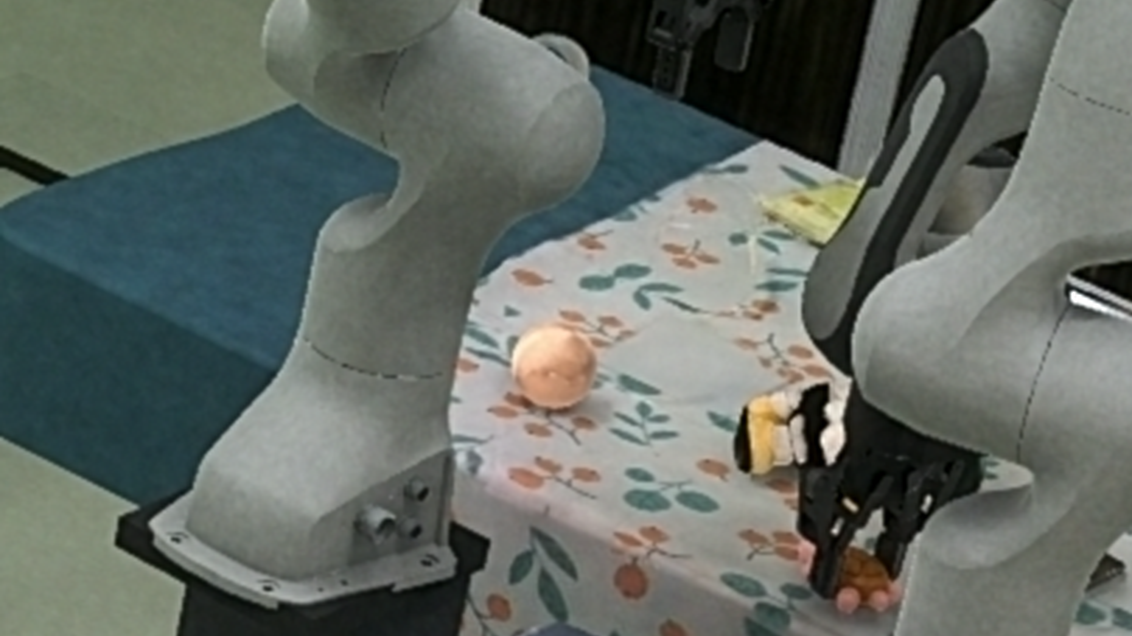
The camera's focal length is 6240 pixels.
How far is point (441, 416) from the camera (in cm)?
426.5
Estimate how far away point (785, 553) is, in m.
4.473
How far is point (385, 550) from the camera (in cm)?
426.7
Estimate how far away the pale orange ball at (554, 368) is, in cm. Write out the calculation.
True size ≈ 6.4 cm
Opposite edges: (554, 322), (554, 409)
Apparent size = 409 − 322 = 87 px
Distance from the camera = focal length × true size ÷ apparent size = 6240 × 6.4 ÷ 87 = 459.0 cm
